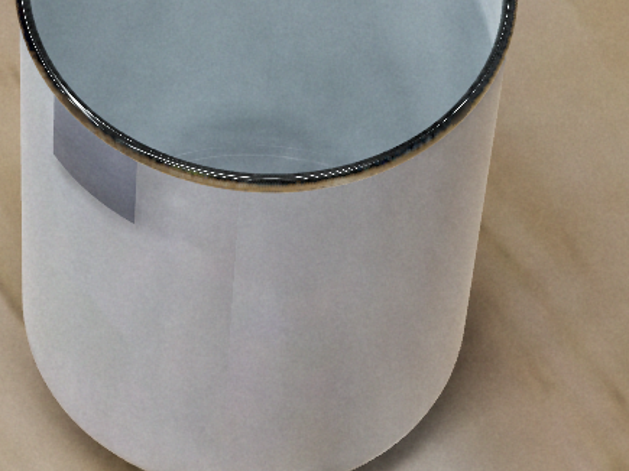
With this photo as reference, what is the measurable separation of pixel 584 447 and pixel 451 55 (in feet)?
0.232

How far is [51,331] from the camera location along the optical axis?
912mm

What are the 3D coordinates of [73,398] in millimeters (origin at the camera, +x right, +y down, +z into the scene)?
(-38, 26, 919)

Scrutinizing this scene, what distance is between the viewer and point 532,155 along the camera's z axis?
3.184 ft

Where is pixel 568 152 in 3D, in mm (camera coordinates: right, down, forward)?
(42, -14, 971)

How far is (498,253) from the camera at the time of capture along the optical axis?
95.9cm

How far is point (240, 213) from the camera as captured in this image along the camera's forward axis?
0.853 m

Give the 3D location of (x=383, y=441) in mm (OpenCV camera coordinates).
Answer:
(11, 32, 921)

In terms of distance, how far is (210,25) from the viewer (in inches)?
36.76

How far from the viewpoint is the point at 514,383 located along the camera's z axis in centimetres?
94.4

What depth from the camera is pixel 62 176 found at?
34.32 inches

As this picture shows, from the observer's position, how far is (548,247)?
0.960 meters

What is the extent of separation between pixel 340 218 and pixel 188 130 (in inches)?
4.03

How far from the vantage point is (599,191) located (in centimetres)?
96.7
